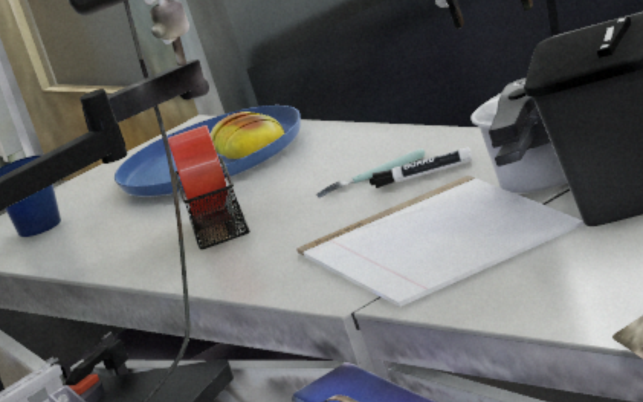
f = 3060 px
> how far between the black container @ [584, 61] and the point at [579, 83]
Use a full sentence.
The direct distance between the black container @ [584, 61] and the point at [579, 83] works out to 0.05 metres.
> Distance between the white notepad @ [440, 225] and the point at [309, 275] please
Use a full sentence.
The direct distance between the white notepad @ [440, 225] and the point at [309, 275] works out to 0.15 metres.
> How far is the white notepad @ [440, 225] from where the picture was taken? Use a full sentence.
By my estimate, the white notepad @ [440, 225] is 3.27 metres from the camera.
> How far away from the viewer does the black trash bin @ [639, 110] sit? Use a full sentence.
The black trash bin @ [639, 110] appears at a camera distance of 3.07 metres.
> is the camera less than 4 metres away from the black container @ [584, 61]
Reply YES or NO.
YES
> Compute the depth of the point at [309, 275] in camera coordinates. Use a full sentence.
From where the picture was taken, the point at [309, 275] is about 3.27 metres away.
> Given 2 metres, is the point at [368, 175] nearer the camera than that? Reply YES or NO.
NO
